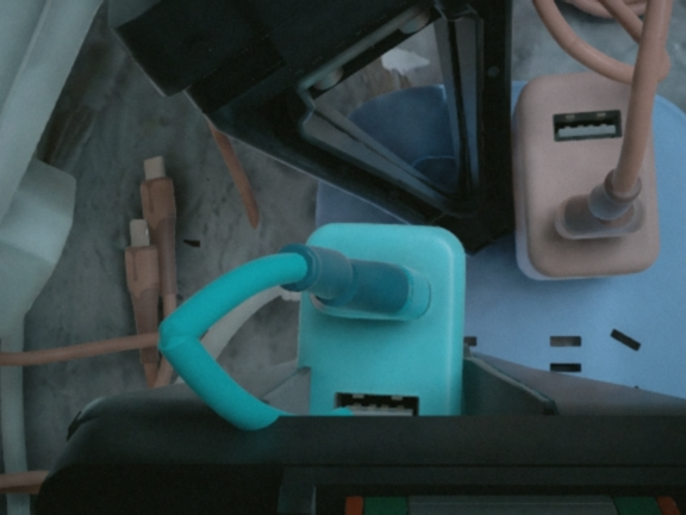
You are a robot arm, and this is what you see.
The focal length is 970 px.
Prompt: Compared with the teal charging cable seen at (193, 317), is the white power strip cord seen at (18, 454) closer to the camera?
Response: no

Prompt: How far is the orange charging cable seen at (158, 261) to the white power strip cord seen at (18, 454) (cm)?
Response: 6.8 cm

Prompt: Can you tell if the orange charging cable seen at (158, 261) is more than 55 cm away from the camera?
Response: no

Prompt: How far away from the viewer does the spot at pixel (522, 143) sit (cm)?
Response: 19.2 cm

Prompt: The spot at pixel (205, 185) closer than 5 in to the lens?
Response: no

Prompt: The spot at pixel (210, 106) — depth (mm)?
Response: 181 mm

